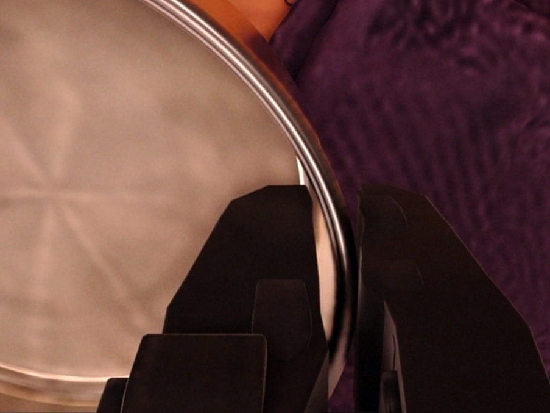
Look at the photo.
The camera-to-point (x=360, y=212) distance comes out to 3.7 in.
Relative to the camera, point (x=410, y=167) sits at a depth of 5.3 in.
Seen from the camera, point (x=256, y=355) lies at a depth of 2.5 in.
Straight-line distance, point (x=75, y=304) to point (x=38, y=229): 0.7 in.
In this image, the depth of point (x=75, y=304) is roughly 5.2 in.
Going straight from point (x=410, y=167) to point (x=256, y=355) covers 3.1 in.
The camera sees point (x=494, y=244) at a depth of 5.8 in.
